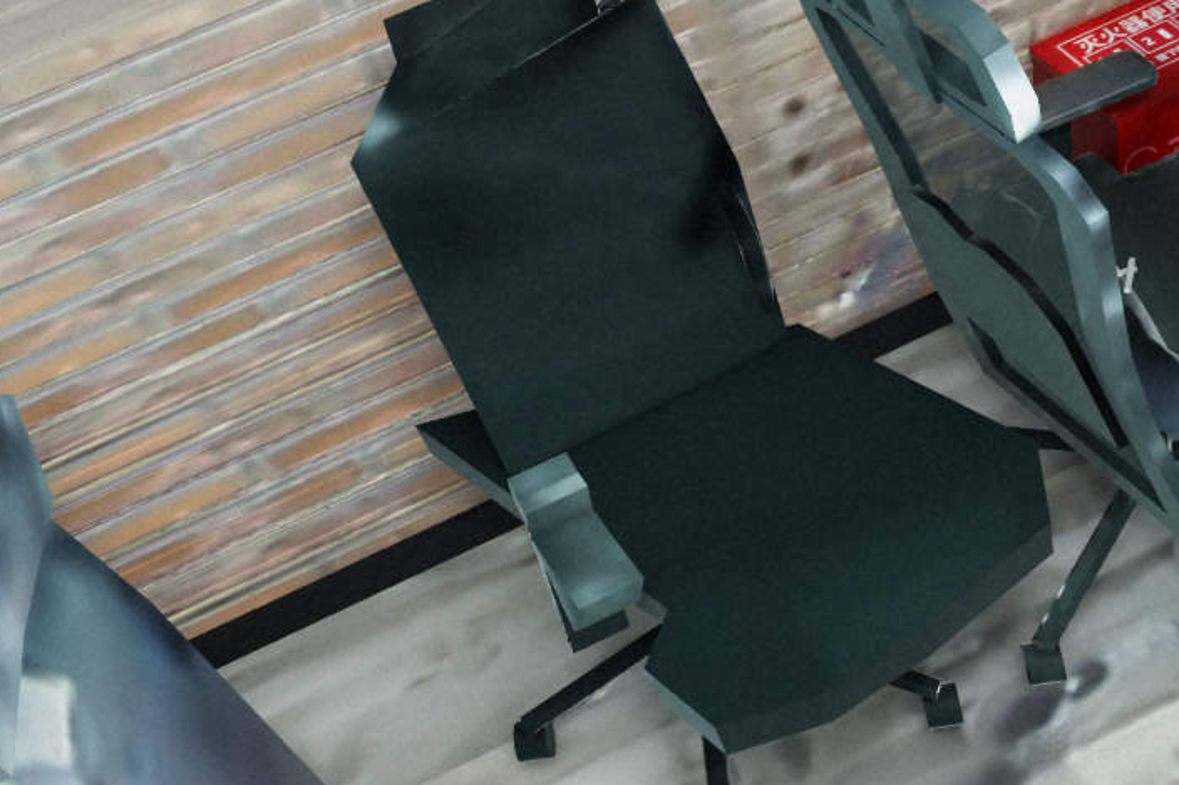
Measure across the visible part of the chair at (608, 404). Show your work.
Real span: about 93.2 cm
Endpoints: (368, 122), (862, 701)
Span in pixels = sqrt((862 - 368)^2 + (701 - 122)^2) = 761 px
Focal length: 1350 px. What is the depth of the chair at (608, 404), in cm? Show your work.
Distance from the camera = focal length * real span / span in pixels = 1350 * 93.2 / 761 = 165.3 cm
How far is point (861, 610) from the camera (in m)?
1.662
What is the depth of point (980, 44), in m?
1.283
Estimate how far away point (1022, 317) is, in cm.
166.7
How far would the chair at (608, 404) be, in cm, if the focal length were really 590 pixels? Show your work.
Distance from the camera = focal length * real span / span in pixels = 590 * 93.2 / 761 = 72.3 cm
